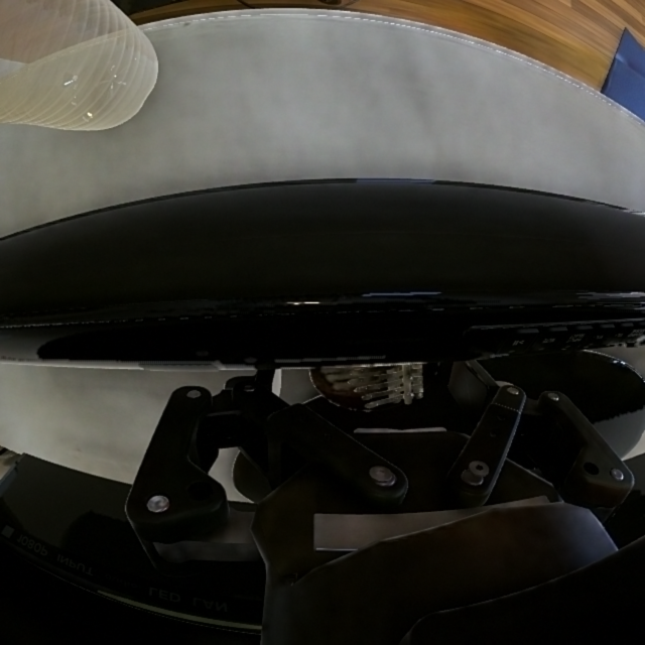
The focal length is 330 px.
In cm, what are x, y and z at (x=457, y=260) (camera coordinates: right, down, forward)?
(3.9, -1.8, 9.0)

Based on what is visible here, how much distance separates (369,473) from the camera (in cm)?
6.9

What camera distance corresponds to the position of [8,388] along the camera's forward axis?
8.16 inches

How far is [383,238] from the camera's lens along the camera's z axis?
0.093m

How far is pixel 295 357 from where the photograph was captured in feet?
0.330

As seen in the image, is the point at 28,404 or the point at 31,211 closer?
the point at 31,211

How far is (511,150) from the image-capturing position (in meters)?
0.144

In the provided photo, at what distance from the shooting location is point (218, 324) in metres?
0.090

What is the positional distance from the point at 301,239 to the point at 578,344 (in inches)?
4.16

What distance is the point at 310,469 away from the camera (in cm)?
7.9

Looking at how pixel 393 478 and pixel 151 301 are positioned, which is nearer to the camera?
pixel 393 478

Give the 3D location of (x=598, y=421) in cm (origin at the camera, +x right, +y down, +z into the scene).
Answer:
(24.3, 8.7, 21.3)

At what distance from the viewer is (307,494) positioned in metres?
0.070

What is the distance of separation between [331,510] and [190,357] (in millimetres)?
64

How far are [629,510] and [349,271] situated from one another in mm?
266

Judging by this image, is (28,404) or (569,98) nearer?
(569,98)

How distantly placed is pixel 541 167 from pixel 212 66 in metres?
0.186
